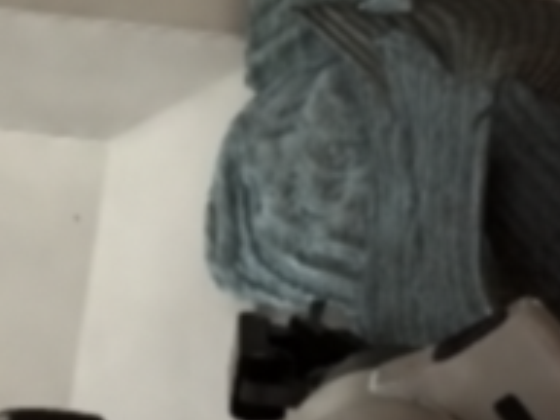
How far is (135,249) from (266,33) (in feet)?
0.471

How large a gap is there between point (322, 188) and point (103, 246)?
18.4cm

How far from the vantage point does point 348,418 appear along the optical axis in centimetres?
118.2

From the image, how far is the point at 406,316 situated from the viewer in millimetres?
1404

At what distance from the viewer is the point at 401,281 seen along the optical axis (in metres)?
1.418

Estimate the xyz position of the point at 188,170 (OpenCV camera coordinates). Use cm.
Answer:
(-4.4, -1.9, 158.5)

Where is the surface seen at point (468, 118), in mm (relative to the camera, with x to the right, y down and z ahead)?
(79, -39, 1399)

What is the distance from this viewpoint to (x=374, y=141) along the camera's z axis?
4.800 feet

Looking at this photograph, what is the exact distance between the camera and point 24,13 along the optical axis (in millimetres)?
1550

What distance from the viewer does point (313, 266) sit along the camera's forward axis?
146.9cm

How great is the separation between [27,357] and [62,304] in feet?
0.104

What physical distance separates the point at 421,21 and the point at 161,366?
20.8 centimetres

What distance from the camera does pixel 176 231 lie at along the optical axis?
1.576 meters

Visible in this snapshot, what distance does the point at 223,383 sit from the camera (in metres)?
1.499

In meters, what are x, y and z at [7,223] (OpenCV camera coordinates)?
(-0.135, 0.006, 1.643)

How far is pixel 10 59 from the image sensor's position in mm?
1592
